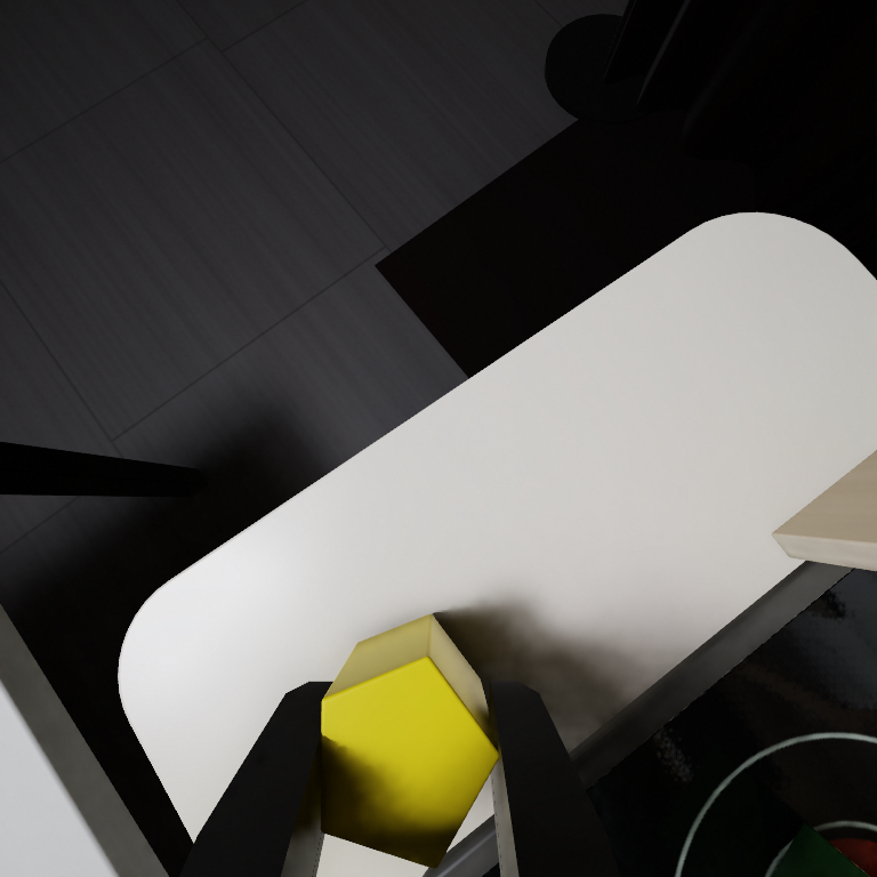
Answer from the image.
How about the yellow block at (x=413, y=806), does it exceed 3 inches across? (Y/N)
N

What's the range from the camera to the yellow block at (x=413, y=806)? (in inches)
Looks like 3 inches.

